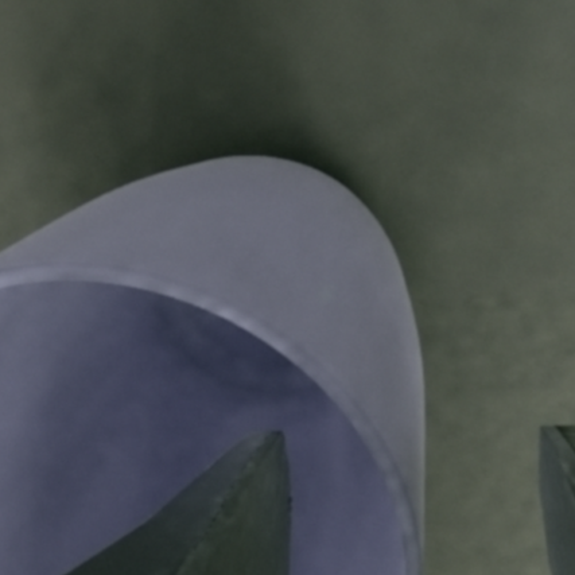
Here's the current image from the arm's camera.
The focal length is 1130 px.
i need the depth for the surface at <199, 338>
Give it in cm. 24.7
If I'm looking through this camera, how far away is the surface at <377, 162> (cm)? 23.0
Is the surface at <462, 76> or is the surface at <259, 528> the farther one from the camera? surface at <462, 76>
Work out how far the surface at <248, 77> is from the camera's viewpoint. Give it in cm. 22.9
